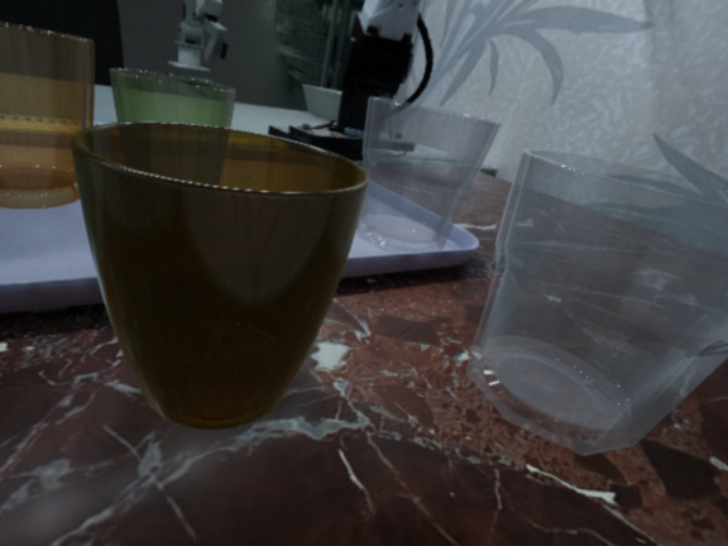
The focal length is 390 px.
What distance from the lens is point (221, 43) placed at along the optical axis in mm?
929

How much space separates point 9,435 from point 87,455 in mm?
23

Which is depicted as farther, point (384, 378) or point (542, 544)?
point (384, 378)

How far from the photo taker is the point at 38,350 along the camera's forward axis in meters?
0.123

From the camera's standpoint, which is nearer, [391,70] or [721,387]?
[721,387]

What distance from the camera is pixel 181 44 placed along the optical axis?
1.017m

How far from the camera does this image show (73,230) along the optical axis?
194 mm

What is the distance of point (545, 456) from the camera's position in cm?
14.1

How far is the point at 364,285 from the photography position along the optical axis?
22.4 centimetres

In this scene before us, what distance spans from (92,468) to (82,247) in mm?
129

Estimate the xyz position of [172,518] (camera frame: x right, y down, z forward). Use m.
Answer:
(-0.047, 0.060, 0.090)

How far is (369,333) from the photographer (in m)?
0.182

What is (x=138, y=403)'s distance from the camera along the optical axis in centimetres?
11.5

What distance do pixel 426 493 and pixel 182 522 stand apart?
0.067 metres

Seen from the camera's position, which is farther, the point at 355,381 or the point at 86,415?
the point at 355,381

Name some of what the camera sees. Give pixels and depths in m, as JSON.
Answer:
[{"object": "dark amber glass", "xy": [180, 225], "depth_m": 0.071}, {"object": "clear glass", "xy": [664, 291], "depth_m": 0.110}]

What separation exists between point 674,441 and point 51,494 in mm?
210

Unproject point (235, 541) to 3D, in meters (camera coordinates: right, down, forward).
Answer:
(-0.031, 0.064, 0.090)
